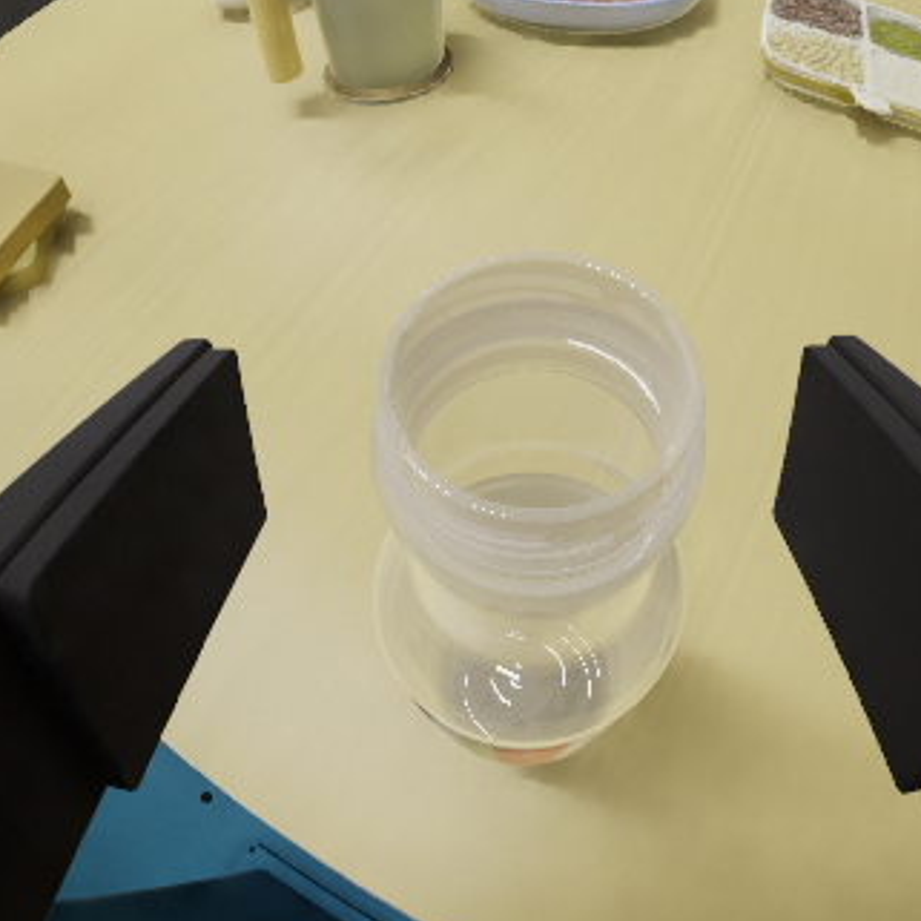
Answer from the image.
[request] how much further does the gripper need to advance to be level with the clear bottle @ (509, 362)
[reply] 1.7 cm
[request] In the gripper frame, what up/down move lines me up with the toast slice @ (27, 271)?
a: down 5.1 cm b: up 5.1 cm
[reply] a: down 5.1 cm
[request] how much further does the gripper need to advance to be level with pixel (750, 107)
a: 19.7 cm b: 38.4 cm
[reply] b: 38.4 cm
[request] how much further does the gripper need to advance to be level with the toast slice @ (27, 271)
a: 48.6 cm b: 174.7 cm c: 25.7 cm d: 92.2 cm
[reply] c: 25.7 cm
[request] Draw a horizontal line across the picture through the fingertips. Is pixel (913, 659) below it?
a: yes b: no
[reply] a: yes
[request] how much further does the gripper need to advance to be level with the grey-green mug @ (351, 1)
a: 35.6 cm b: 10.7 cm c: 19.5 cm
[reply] a: 35.6 cm
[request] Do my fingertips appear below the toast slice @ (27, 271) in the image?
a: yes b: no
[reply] a: yes
